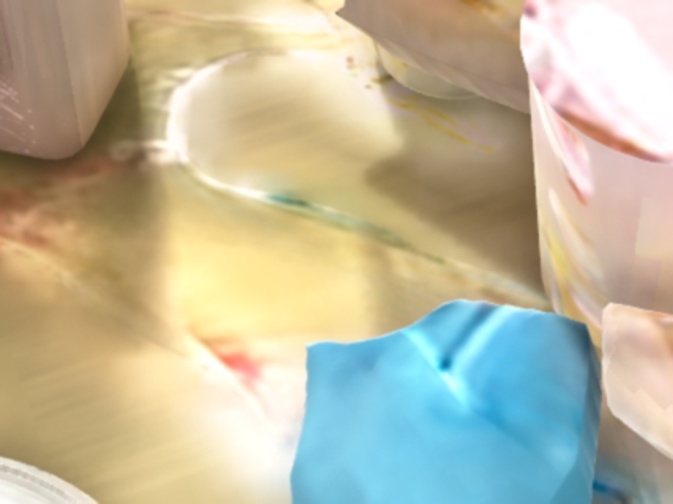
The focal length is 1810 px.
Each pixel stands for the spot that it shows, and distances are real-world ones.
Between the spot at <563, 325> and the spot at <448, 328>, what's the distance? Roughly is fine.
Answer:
3 cm
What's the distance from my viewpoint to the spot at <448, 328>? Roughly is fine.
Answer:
48 cm
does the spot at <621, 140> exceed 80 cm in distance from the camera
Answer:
Nope
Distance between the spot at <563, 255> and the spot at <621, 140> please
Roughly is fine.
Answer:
7 cm
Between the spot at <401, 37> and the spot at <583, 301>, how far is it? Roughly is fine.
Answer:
10 cm
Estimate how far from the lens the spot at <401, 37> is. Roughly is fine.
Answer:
54 cm
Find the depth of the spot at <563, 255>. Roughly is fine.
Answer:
50 cm
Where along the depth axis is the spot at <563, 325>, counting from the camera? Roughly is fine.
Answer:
47 cm
